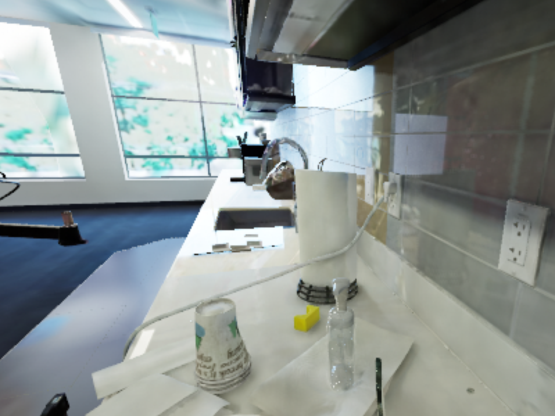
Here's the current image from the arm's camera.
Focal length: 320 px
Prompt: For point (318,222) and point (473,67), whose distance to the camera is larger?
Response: Point (318,222) is further.

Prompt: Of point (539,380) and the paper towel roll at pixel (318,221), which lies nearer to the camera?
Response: Point (539,380).

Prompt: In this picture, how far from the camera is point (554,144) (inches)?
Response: 13 inches from the camera.

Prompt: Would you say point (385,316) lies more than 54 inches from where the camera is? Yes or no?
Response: no

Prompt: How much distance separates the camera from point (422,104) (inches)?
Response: Close to 26 inches.

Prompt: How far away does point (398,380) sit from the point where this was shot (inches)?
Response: It's roughly 19 inches from the lens.

